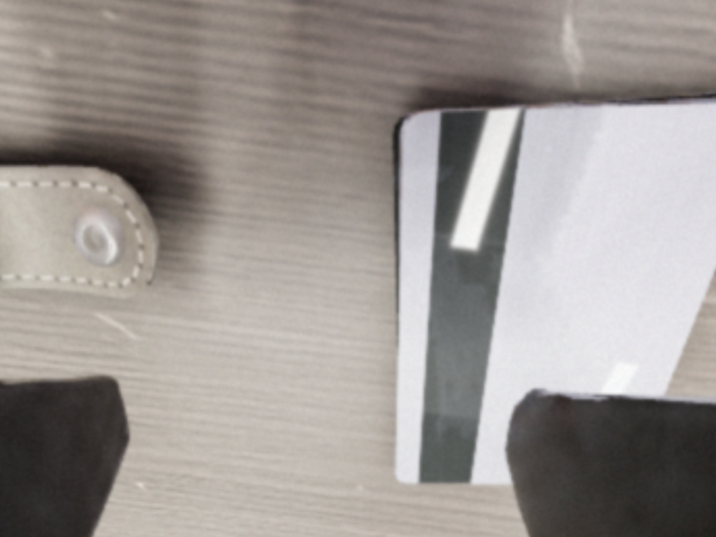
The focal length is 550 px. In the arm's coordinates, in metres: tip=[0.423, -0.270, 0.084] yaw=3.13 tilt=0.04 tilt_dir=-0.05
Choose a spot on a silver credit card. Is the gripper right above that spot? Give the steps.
Silver credit card: at (502, 253)
Spot straight below the gripper: (330, 274)
Error right in the image: about 0.030 m
Error up in the image: about 0.007 m
Image right, in the arm's axes = (cos(yaw), sin(yaw)) = (cos(3.13), sin(3.13)) = (-1.000, 0.012)
Image up, in the arm's axes = (-sin(yaw), cos(yaw)) = (-0.012, -1.000)
Move = error right * image right + error up * image up = 0.030 * (-1.000, 0.012) + 0.007 * (-0.012, -1.000) = (-0.030, -0.007) m
New position = tip + move = (0.423, -0.270) + (-0.030, -0.007) = (0.393, -0.277) m
Distance to move = sqrt((-0.030)^2 + (-0.007)^2) = 0.031 m
Lined up (within 0.02 m)? 0.031 >= 0.02, so no
